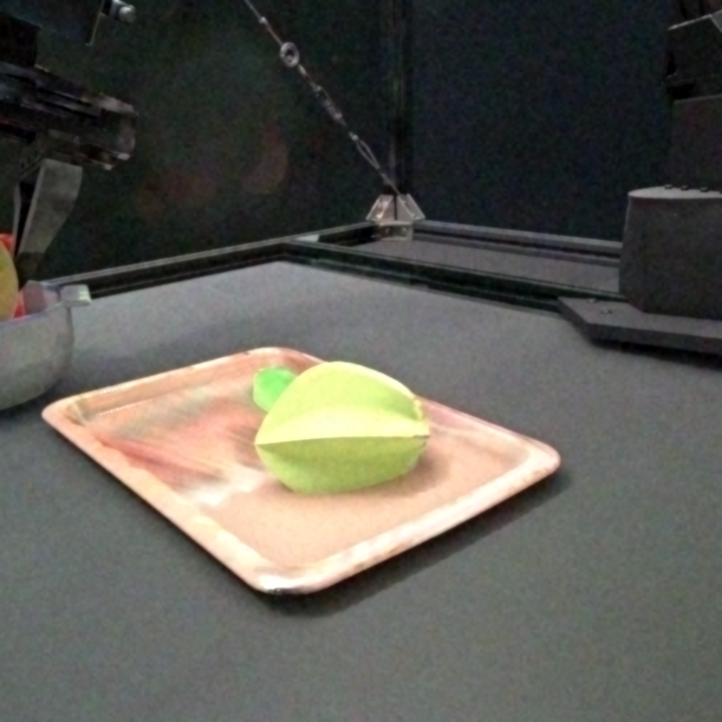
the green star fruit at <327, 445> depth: 31 cm.
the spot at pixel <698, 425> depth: 38 cm.
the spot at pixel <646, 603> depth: 25 cm.
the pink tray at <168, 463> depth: 35 cm.
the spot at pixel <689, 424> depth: 38 cm.
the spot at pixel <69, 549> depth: 29 cm.
